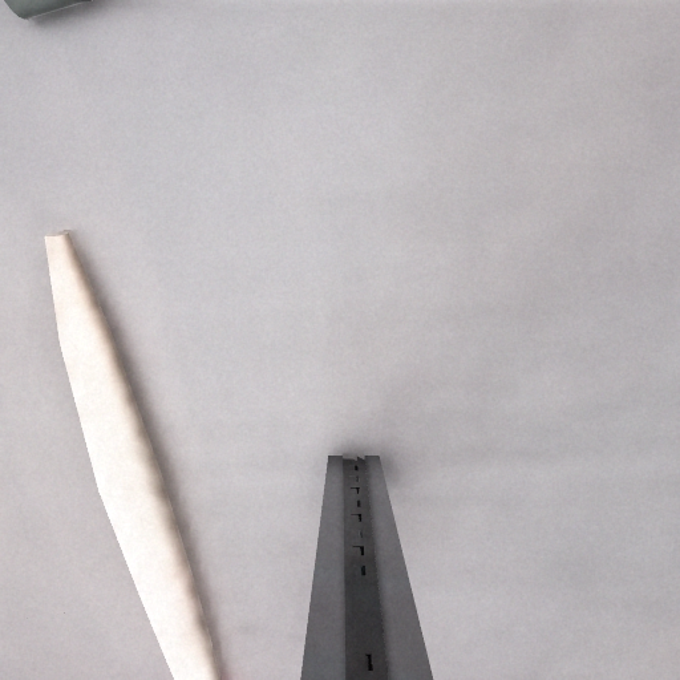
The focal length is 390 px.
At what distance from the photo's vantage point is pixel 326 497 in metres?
0.081

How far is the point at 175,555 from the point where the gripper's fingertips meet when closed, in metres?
0.053

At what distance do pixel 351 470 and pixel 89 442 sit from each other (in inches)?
2.26

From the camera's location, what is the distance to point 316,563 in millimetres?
65

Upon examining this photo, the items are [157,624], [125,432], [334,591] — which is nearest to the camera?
[334,591]

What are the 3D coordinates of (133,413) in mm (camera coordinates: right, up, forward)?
(-44, -16, 83)

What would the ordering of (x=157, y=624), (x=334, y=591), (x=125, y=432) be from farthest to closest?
(x=157, y=624) → (x=125, y=432) → (x=334, y=591)

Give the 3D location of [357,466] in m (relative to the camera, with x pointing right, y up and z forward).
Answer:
(0.004, -0.030, 0.091)

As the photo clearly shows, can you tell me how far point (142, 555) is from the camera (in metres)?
0.099

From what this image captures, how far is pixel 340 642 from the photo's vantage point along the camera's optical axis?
0.053m

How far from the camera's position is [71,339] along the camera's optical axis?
0.073 meters

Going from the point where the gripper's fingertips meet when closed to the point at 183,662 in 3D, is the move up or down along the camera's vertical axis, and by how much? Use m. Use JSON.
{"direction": "down", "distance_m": 0.070}

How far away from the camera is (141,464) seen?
0.087 meters

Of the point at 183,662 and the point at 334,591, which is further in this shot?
the point at 183,662

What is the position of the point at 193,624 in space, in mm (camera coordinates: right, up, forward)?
(-45, -86, 117)

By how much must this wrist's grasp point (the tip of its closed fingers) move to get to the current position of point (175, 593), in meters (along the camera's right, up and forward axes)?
(-0.049, -0.036, 0.011)

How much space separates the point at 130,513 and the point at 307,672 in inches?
2.45

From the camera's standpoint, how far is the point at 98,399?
0.078 meters

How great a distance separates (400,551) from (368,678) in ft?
0.068

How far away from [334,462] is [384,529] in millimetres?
23

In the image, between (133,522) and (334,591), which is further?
(133,522)

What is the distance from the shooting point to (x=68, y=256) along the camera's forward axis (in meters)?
0.068

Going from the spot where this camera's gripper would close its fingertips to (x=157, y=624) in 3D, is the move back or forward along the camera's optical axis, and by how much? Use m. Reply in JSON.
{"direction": "forward", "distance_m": 0.018}

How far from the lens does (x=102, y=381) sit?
7.7 cm

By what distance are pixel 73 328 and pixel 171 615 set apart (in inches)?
3.61

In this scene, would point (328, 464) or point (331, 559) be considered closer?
point (331, 559)
